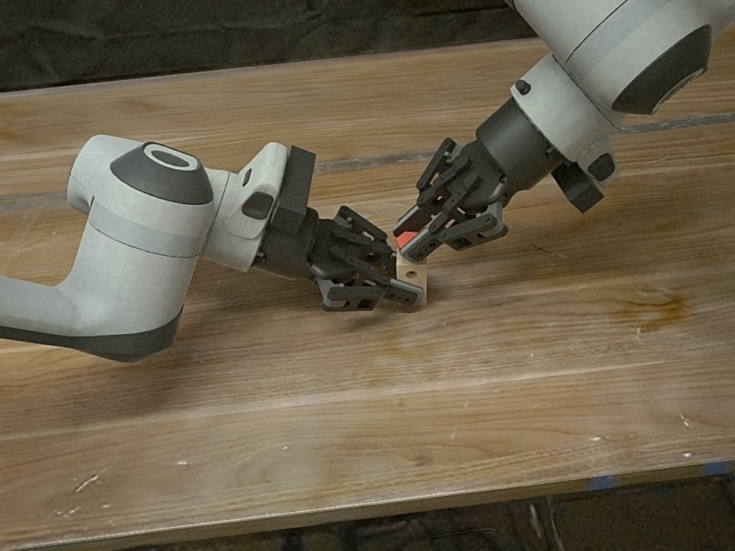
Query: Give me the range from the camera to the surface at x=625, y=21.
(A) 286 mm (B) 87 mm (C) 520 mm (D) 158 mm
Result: C
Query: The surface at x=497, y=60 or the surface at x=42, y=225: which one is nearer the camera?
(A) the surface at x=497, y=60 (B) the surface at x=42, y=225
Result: B
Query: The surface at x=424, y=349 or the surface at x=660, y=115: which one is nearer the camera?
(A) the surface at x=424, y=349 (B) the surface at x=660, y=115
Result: A
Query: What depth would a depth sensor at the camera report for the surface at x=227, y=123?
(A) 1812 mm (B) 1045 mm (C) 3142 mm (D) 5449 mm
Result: B
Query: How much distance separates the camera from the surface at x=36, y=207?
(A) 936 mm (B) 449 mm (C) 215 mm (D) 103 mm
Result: A
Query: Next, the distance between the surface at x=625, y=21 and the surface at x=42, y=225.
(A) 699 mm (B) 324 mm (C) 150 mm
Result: A
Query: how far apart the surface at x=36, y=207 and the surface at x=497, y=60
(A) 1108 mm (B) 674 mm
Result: B
